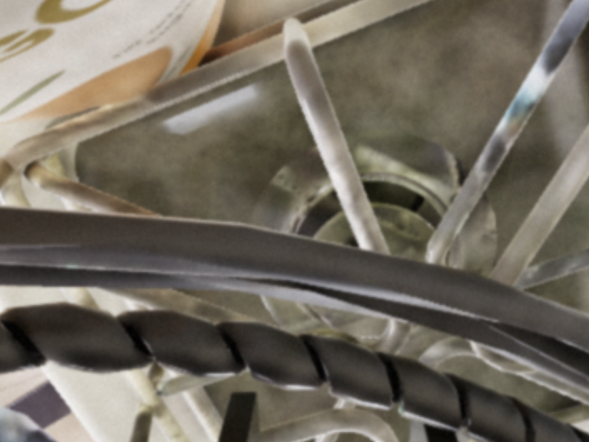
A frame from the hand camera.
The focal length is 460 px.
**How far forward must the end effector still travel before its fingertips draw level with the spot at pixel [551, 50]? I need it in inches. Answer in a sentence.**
The axial distance from the jaws to the spot at pixel [551, 50] is 1.6 inches.

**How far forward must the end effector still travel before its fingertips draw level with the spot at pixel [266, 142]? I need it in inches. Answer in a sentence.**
The forward offset of the spot at pixel [266, 142] from the gripper's fingertips along the tool axis is 3.6 inches.

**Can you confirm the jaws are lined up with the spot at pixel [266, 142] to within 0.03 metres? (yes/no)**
no

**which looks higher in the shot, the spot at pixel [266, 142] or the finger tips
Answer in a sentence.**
In the shot, the spot at pixel [266, 142] appears higher than the finger tips.

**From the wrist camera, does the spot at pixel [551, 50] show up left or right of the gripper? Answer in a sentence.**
In the photo, the spot at pixel [551, 50] is found to the right of the gripper.

